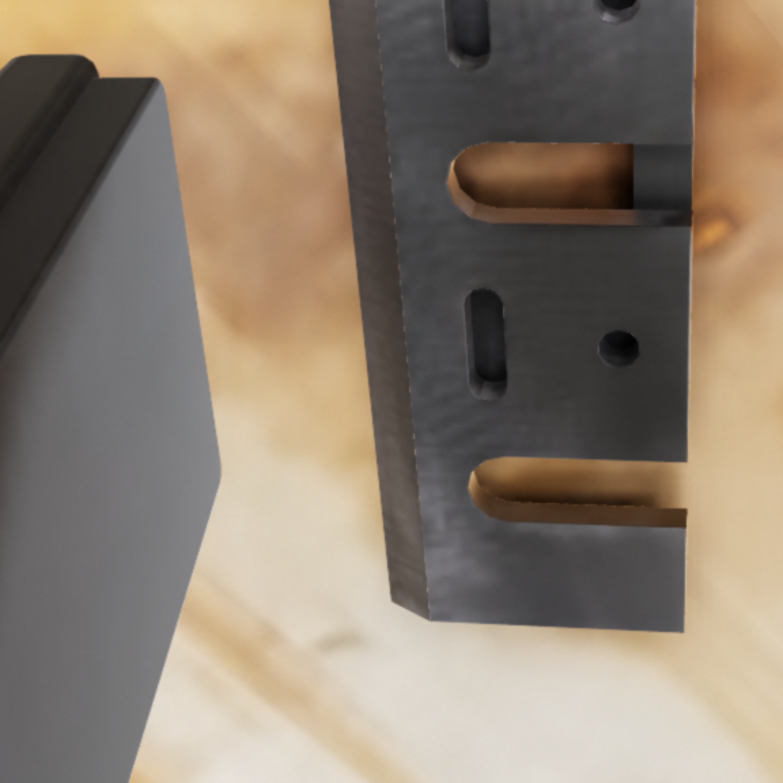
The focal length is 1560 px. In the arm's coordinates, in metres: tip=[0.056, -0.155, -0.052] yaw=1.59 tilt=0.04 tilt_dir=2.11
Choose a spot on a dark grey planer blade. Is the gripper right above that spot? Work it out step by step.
Dark grey planer blade: pixel (538, 377)
Spot straight below the gripper: (554, 34)
Error right in the picture ≈ -0.002 m
Error up in the picture ≈ -0.028 m
Picture right, in the arm's axes = (cos(yaw), sin(yaw)) = (cos(1.59), sin(1.59)) = (-0.019, 1.000)
Picture up, in the arm's axes = (-sin(yaw), cos(yaw)) = (-1.000, -0.019)
Move = error right * picture right + error up * picture up = -0.002 * (-0.019, 1.000) + (-0.028) * (-1.000, -0.019) = (0.028, -0.001) m
New position = tip + move = (0.056, -0.155) + (0.028, -0.001) = (0.084, -0.156) m
Length of the move = sqrt(0.028^2 + (-0.001)^2) = 0.028 m
Lined up (within 0.02 m)? 0.028 >= 0.02, so no
